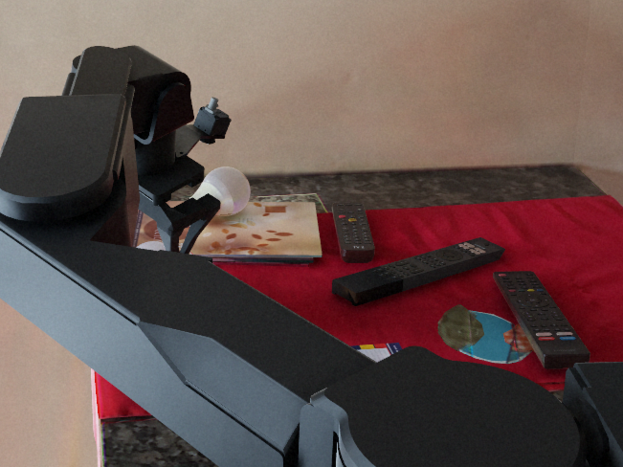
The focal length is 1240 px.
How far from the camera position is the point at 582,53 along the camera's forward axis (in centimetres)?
171.7

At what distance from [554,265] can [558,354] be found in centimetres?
25.5

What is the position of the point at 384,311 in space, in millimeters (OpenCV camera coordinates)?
(78, 83, 1331)

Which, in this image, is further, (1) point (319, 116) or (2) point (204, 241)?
(1) point (319, 116)

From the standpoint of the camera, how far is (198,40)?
5.279ft

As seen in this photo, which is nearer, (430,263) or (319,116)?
(430,263)

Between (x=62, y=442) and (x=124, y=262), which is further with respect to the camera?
(x=62, y=442)

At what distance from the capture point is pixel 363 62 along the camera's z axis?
5.455 feet

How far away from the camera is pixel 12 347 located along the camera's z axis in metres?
1.72

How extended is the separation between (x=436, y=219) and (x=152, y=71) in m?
0.58

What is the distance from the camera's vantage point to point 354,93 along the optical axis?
1.68 meters

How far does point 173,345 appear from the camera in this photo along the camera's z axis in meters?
0.71

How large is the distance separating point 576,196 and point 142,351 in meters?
1.06

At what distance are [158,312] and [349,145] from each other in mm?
1006

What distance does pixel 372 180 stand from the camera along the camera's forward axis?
170.3 centimetres

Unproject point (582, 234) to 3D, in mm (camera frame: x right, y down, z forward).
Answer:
(336, 2, 1539)

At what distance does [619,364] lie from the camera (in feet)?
2.17
